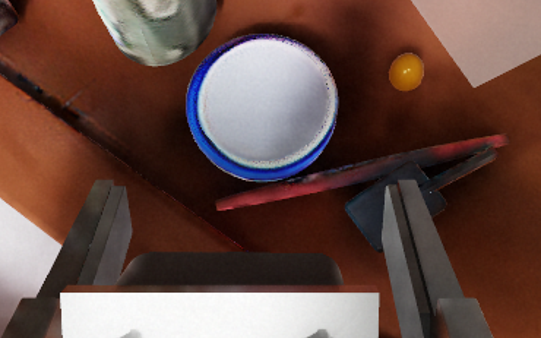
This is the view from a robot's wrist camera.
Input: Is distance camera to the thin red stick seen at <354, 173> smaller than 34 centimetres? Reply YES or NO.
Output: YES
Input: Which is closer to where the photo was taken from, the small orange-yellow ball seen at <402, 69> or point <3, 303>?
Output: The small orange-yellow ball seen at <402, 69>
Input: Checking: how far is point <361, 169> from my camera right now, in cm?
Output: 20.3 centimetres
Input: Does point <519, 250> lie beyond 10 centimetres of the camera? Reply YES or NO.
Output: YES
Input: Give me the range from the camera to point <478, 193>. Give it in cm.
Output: 20.4 centimetres
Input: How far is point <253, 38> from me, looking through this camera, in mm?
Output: 206 millimetres
